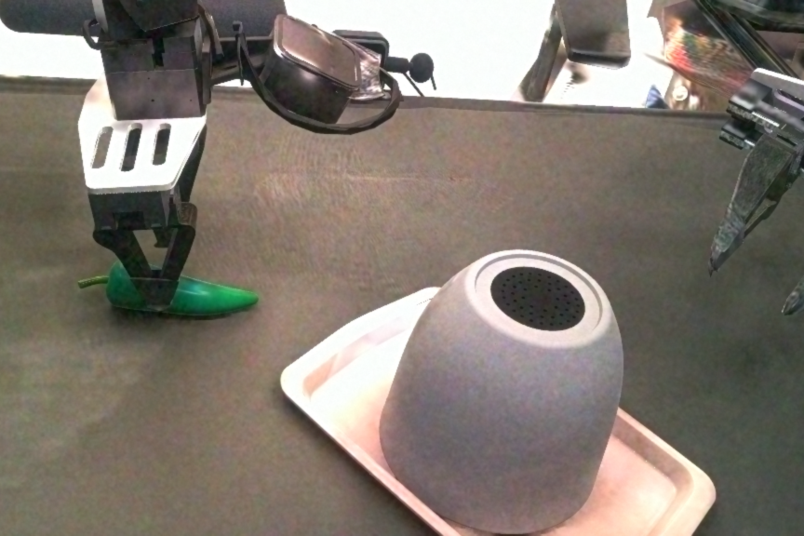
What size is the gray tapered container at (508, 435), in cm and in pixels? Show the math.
True span ≈ 14.7 cm
Edge pixels: (462, 524), (552, 254)
Span in the image = √((552 − 462)² + (524 − 254)²) = 285 px
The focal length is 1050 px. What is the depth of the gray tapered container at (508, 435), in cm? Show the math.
Distance from the camera = focal length × true span ÷ span in the image = 1050 × 14.7 ÷ 285 = 54.2 cm
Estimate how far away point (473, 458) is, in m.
0.516
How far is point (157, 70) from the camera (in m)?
0.526
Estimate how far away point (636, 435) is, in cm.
60.2
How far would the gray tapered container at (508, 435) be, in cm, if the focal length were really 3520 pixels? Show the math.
Distance from the camera = focal length × true span ÷ span in the image = 3520 × 14.7 ÷ 285 = 181.6 cm
